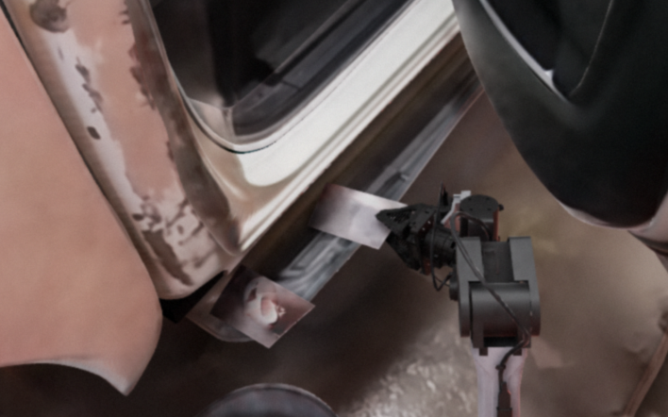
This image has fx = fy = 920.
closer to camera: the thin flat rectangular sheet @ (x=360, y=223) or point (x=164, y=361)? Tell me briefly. Should be the thin flat rectangular sheet @ (x=360, y=223).
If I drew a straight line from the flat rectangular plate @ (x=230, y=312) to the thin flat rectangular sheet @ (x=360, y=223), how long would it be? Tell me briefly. Somewhere around 0.26 m.
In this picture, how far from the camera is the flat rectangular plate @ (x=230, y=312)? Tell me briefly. 1.42 m from the camera.
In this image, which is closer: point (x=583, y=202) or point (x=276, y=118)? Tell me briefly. Going with point (x=583, y=202).
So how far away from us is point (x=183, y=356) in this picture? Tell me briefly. Somewhere near 1.84 m.
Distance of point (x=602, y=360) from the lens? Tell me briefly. It's 1.76 m away.
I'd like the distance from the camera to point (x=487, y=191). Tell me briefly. Its depth is about 2.04 m.
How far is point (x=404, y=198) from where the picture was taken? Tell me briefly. Its depth is about 2.04 m.
